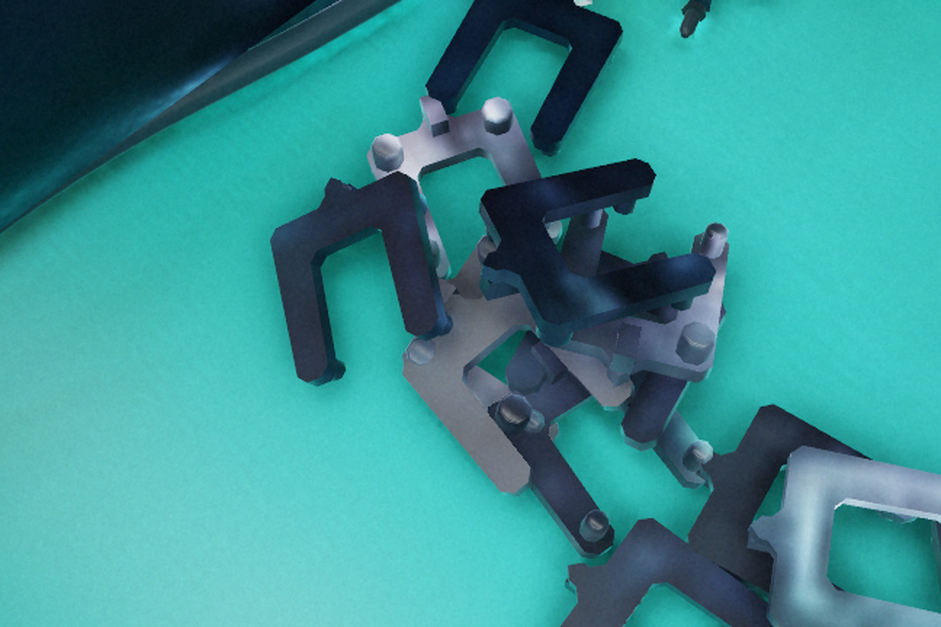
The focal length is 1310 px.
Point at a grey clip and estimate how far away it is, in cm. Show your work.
Location: (469, 134)
Opposite edges: (369, 151), (522, 133)
Span in the image = sqrt((522 - 369)^2 + (151 - 133)^2) = 154 px
True span: about 2.3 cm
Depth = focal length * true span / span in the image = 1310 * 2.3 / 154 = 19.6 cm
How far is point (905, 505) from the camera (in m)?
0.157
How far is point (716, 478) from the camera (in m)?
0.165
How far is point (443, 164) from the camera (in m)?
0.190
